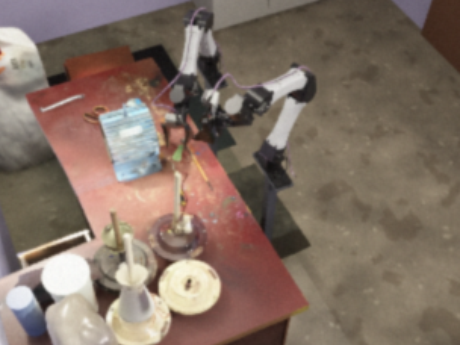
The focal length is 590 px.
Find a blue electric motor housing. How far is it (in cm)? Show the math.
Pixel: (129, 142)
Endpoints: (121, 108), (143, 175)
Apparent size = √((143 − 121)² + (175 − 108)²) = 71 px
True size ≈ 26.9 cm
Depth = focal length × true size / apparent size = 590 × 26.9 / 71 = 223.5 cm
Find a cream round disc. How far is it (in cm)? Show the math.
Pixel: (203, 286)
Endpoints: (159, 287), (220, 287)
Apparent size = 220 − 159 = 61 px
True size ≈ 20.6 cm
Depth = focal length × true size / apparent size = 590 × 20.6 / 61 = 199.2 cm
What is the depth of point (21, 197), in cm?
361.2
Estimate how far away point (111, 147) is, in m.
2.190
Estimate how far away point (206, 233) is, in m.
2.118
